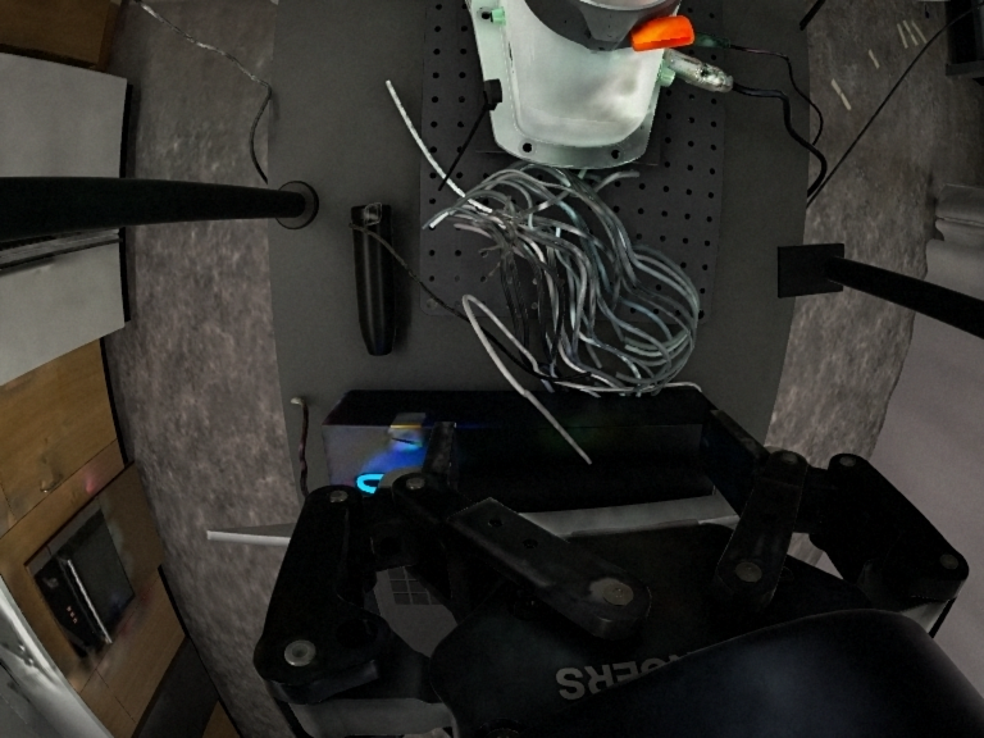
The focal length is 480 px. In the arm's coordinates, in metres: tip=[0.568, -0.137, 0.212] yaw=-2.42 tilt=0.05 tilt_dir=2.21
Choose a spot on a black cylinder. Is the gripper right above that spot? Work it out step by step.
Black cylinder: pixel (365, 251)
Spot straight below the gripper: (519, 281)
Error right in the picture ~ -0.144 m
Error up in the picture ~ 0.039 m
Picture right, in the arm's axes = (cos(yaw), sin(yaw)) = (cos(-2.42), sin(-2.42)) = (-0.751, -0.661)
Picture up, in the arm's axes = (-sin(yaw), cos(yaw)) = (0.661, -0.751)
Move = error right * picture right + error up * picture up = -0.144 * (-0.751, -0.661) + 0.039 * (0.661, -0.751) = (0.134, 0.066) m
New position = tip + move = (0.568, -0.137) + (0.134, 0.066) = (0.702, -0.071) m
Distance to move = sqrt(0.134**2 + 0.066**2) = 0.149 m
Lined up (within 0.02 m)? 0.149 >= 0.02, so no
